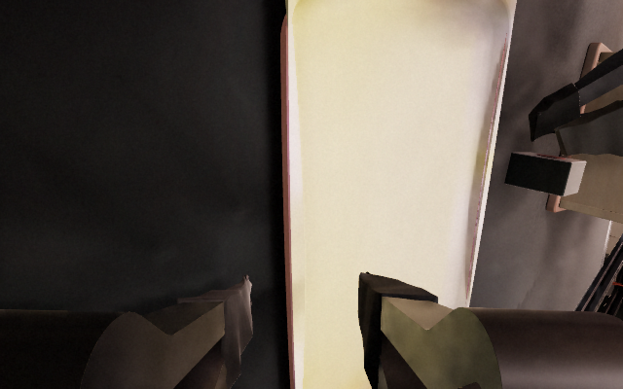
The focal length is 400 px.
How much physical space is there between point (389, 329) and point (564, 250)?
0.452m

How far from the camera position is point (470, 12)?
7.27 inches

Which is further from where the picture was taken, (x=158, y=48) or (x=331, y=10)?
(x=331, y=10)

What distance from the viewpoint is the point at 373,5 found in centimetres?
14.5

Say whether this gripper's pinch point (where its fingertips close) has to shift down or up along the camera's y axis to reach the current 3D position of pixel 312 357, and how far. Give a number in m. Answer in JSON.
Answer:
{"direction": "down", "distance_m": 0.039}

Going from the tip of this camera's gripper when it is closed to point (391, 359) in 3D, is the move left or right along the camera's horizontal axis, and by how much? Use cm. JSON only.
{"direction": "right", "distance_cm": 2.1}

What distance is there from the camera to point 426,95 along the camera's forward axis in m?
0.181

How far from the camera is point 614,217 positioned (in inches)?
12.87

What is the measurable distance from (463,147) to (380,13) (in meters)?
0.097

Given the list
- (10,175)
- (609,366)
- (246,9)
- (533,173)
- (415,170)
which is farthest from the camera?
(533,173)

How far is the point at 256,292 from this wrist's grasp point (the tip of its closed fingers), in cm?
3.0

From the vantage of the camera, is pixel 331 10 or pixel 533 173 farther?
pixel 533 173

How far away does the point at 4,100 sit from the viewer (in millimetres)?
83

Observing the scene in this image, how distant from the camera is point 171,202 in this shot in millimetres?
114

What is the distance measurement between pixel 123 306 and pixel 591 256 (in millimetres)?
644

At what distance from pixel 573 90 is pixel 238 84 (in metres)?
0.194

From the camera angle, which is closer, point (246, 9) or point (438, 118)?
point (246, 9)

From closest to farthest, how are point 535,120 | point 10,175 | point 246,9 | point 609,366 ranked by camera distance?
point 609,366 → point 10,175 → point 246,9 → point 535,120

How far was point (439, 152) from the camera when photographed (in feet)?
0.655

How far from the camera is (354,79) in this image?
0.485 ft

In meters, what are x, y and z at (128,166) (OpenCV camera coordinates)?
(-0.048, -0.007, 0.104)

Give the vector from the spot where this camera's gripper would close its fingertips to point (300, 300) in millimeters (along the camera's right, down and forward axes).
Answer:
(-2, 6, 23)

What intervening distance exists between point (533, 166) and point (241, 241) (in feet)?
0.715

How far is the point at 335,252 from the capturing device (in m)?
0.166

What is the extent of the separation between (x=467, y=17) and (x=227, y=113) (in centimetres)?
13.2

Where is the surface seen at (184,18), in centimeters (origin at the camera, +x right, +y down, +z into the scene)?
(-3.3, -4.6, 10.4)

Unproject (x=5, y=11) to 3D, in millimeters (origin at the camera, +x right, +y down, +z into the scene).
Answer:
(-62, -37, 80)
